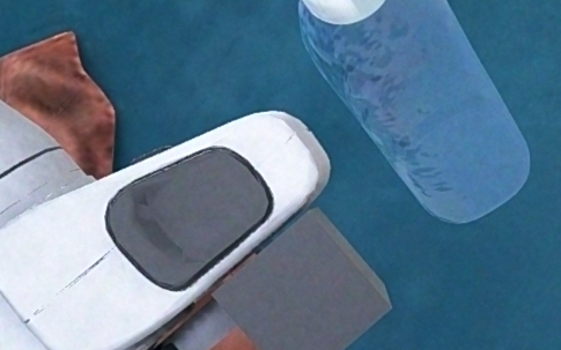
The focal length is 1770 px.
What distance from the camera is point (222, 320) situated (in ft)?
1.248

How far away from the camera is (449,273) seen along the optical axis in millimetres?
698

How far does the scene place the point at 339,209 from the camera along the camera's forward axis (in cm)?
72.5

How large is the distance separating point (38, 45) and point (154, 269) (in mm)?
453

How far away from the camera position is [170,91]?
773mm

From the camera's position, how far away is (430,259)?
2.307ft

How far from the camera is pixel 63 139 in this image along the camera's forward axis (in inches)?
30.10

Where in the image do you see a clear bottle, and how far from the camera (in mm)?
(465, 155), 648 mm

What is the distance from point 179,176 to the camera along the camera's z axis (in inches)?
14.11

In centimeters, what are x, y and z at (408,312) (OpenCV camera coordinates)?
(5.1, 5.4, 69.8)

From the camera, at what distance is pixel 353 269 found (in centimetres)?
34.4

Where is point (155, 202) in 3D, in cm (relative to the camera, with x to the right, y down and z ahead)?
(-2.5, 0.6, 35.9)

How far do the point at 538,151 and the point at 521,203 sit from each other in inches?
0.89

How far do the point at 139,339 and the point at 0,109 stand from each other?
64 mm

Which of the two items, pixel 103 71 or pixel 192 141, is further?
pixel 103 71

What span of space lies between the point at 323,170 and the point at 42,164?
6.0cm

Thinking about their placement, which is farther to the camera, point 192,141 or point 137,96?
point 137,96

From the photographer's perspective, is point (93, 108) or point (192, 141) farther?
point (93, 108)
